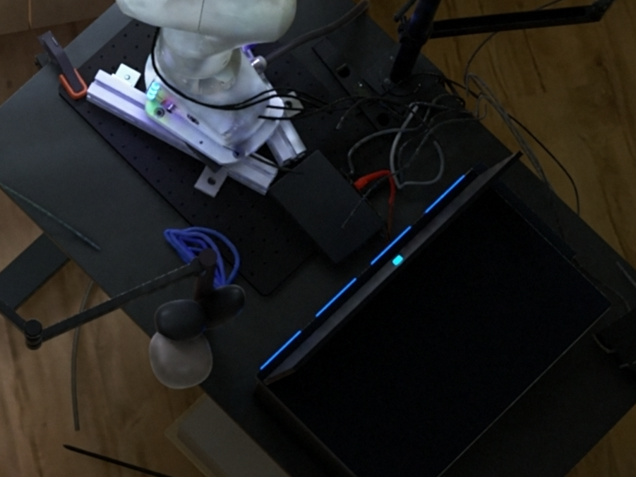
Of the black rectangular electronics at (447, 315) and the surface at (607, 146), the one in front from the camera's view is the black rectangular electronics at (447, 315).
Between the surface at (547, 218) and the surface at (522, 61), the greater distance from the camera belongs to the surface at (522, 61).
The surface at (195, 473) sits 4.6m from the camera.
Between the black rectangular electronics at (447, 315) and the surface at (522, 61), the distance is 1.1m.
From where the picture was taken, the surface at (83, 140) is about 4.0m away.
